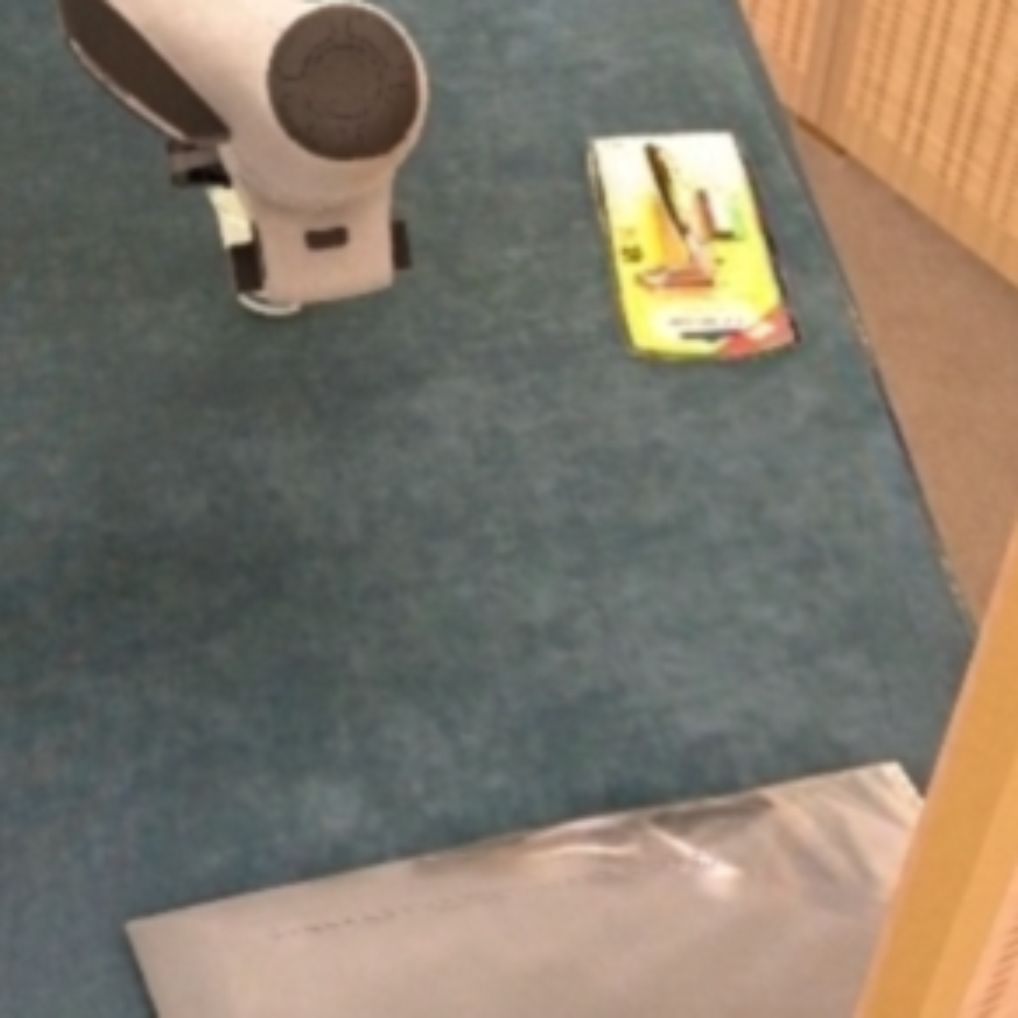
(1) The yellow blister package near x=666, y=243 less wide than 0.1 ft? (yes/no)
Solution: no
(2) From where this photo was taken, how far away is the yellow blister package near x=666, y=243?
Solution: approx. 5.0 ft
